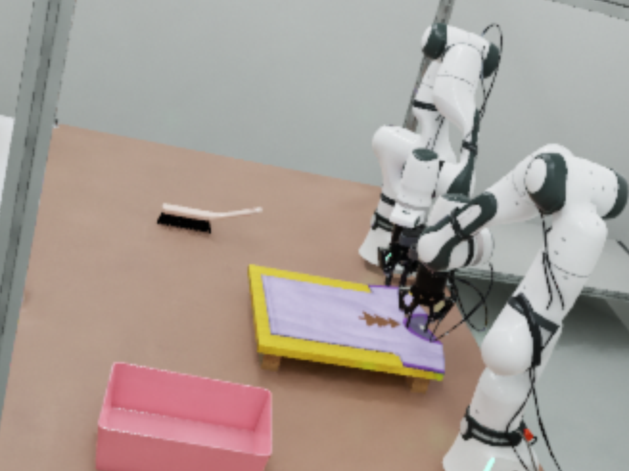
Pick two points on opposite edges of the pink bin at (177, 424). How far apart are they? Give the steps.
Actual span ≈ 32.8 cm
Opposite edges: (100, 414), (272, 443)
Apparent span = √((272 - 100)² + (443 - 414)²) = 174 px
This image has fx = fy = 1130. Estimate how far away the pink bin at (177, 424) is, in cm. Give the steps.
Depth = focal length × actual span / apparent span = 1130 × 32.8 / 174 = 213.0 cm
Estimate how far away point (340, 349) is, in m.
2.637
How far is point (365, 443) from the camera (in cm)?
244.0
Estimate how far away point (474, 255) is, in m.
2.504
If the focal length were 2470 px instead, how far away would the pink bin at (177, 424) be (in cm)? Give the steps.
Depth = focal length × actual span / apparent span = 2470 × 32.8 / 174 = 465.6 cm
